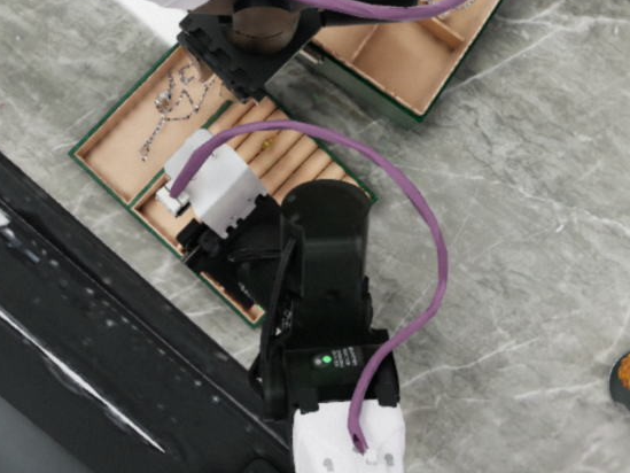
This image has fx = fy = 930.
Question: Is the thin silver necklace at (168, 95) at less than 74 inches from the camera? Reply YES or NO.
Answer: YES.

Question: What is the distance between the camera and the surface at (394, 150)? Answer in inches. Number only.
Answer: 32.7

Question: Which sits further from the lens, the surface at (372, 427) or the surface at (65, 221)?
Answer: surface at (65, 221)

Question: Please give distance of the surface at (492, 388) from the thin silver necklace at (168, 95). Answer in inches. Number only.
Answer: 15.2

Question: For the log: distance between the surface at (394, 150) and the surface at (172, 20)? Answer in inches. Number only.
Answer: 8.9

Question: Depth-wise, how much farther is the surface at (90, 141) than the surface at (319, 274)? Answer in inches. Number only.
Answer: 8.0

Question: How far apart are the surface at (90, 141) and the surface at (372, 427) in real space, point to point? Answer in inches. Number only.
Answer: 15.0

